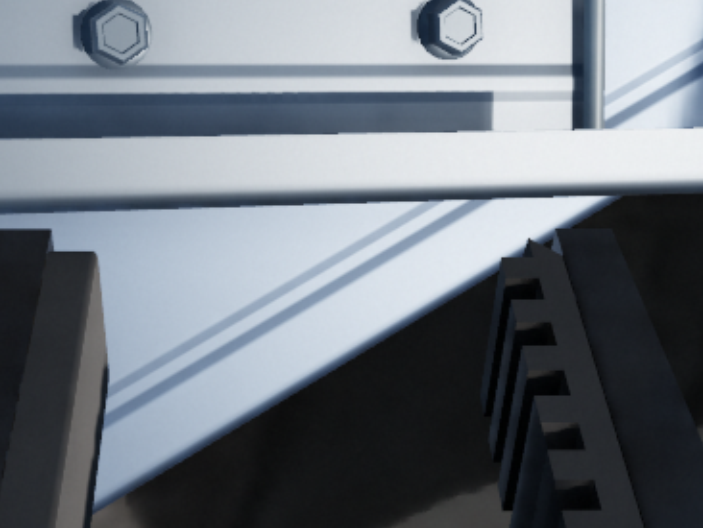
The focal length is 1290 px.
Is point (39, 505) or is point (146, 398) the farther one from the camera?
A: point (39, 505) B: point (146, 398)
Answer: B
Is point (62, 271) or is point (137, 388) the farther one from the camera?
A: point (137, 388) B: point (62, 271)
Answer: A
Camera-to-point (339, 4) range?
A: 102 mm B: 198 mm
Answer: B
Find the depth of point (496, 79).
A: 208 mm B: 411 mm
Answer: A
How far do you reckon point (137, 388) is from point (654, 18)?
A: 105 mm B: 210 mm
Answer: A
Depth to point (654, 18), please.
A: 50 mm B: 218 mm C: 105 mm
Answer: B
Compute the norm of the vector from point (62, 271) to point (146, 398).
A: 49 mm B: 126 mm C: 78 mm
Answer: B
